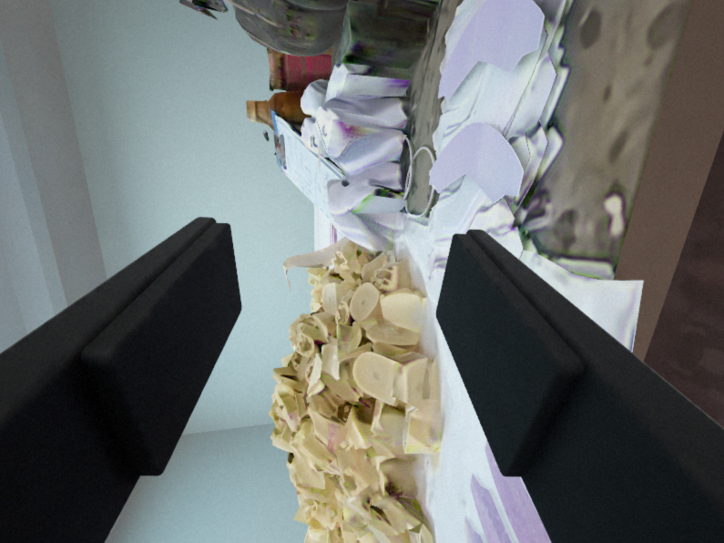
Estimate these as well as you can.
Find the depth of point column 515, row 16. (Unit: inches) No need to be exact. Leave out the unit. 7
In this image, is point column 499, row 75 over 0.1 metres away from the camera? Yes
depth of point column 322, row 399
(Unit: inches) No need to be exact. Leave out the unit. 15
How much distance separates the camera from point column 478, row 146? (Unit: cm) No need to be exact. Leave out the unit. 21
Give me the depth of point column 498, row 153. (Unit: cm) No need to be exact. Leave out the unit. 19
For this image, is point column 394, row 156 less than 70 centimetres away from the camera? Yes
